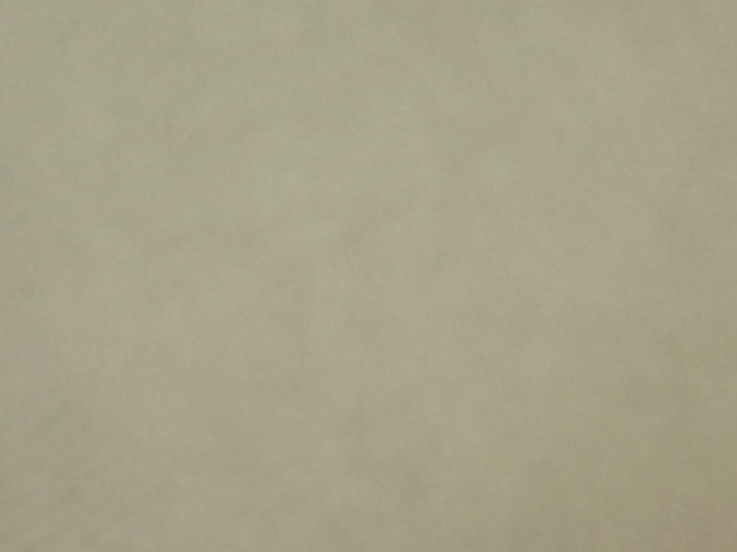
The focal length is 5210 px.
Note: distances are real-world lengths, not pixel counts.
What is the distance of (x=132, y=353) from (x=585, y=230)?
2.81 inches

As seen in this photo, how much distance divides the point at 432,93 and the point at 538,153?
1.8 centimetres

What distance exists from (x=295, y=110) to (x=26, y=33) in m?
0.042

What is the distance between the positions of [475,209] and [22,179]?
0.069 metres

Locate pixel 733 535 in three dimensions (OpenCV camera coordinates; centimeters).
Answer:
(5.5, 3.9, 78.7)

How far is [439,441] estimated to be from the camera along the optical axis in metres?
0.783

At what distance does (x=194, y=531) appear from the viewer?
2.550ft

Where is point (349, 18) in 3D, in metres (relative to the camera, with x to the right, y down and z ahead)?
(-0.003, -0.039, 0.789)

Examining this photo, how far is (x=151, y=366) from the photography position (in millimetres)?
779

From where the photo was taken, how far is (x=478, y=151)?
0.789m

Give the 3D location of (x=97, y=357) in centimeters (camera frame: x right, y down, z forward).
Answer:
(-4.0, 1.2, 77.9)

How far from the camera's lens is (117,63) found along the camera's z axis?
78.4 centimetres

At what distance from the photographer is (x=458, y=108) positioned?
789 mm

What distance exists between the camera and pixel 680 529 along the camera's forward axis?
2.580 feet

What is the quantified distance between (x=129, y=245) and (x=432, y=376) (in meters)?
0.050

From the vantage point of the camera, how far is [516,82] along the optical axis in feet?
2.594

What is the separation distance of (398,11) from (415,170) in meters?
0.024

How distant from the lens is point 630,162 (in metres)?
0.791
